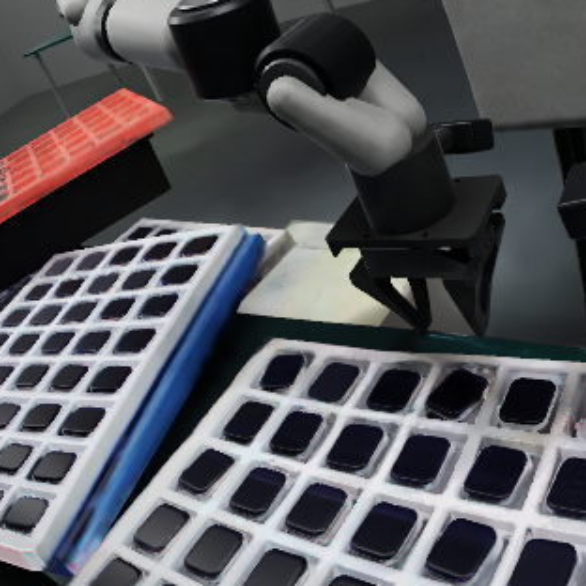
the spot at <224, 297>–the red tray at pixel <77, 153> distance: 49.5 centimeters.
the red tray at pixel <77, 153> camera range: 107.1 centimeters.
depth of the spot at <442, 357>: 53.1 centimeters.
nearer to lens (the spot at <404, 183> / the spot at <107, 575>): The spot at <404, 183>.
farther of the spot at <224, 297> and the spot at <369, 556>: The spot at <224, 297>.
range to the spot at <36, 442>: 61.0 centimeters.
